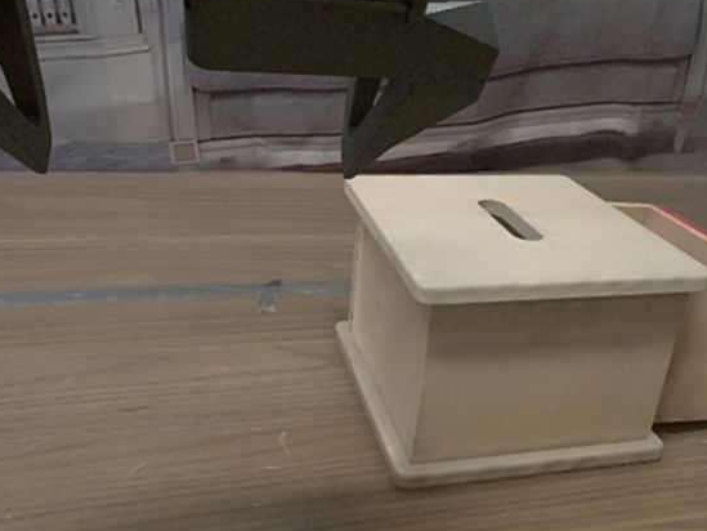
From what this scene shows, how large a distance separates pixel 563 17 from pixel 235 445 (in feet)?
2.087

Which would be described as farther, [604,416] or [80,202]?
[80,202]

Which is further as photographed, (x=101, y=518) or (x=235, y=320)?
(x=235, y=320)

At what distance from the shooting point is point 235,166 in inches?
30.52

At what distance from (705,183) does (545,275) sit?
2.123 ft

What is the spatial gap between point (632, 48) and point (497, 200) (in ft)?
1.704

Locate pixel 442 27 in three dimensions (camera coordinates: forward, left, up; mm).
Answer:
(157, -20, 53)

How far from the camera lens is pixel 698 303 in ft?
1.222

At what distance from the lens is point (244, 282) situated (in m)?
0.539

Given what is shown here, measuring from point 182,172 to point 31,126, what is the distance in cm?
56.4

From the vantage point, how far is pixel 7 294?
1.631 feet

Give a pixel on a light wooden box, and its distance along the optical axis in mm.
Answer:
[447, 286], 308 mm

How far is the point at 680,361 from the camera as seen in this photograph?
0.387m

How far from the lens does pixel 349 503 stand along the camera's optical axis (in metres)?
0.344

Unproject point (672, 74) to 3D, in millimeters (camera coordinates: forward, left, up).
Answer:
(827, -373, 224)

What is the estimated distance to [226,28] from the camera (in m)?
0.147

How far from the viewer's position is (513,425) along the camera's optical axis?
0.361 meters
